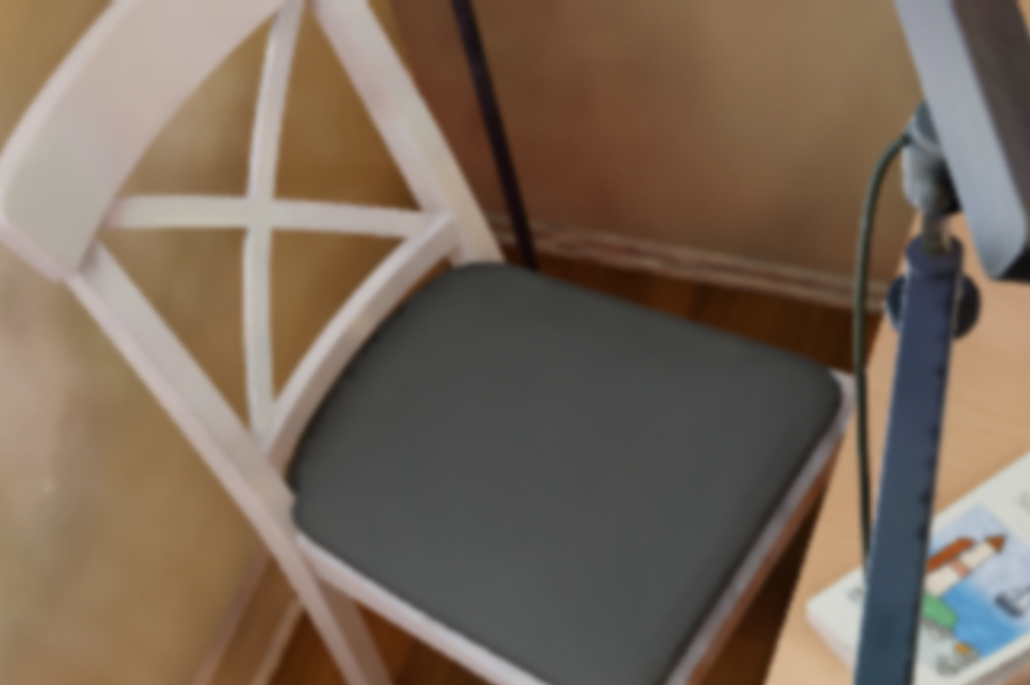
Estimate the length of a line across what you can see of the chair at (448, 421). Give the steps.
True size ~ 70.5 cm
Opposite edges: (33, 102), (729, 638)
Size in the image = sqrt((729 - 33)**2 + (638 - 102)**2) = 878 px
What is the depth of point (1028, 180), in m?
0.632
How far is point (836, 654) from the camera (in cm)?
121.5
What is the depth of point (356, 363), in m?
1.728
